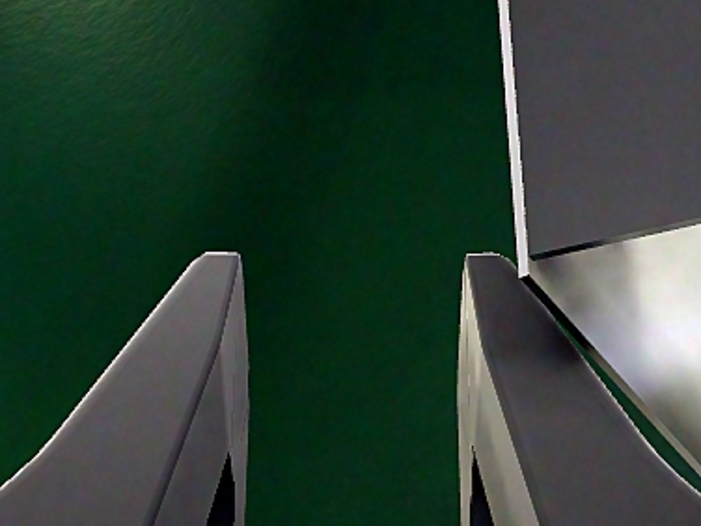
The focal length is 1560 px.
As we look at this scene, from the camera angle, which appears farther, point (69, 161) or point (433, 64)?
point (69, 161)

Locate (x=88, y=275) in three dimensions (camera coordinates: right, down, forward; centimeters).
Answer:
(-9.0, 0.4, 54.1)

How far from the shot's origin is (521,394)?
0.290ft

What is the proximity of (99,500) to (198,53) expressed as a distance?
20.55 inches

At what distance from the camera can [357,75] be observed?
1.814 ft

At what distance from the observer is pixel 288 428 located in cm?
47.4

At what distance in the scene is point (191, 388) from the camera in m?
0.089

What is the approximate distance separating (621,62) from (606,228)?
0.48 inches

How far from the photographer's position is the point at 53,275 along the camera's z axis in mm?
547

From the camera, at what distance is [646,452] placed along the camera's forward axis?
0.268 ft

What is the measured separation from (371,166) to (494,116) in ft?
0.147

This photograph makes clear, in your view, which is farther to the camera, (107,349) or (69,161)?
(69,161)

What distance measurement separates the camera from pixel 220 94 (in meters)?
0.571

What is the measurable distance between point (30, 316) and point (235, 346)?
443 mm

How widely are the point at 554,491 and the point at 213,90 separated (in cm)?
50.6

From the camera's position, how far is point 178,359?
0.093 meters

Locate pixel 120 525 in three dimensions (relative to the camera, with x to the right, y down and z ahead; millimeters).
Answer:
(-11, 12, 75)

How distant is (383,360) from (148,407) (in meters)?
0.390

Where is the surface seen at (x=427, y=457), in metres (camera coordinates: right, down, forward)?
(0.022, 0.056, 0.450)

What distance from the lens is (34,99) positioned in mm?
606
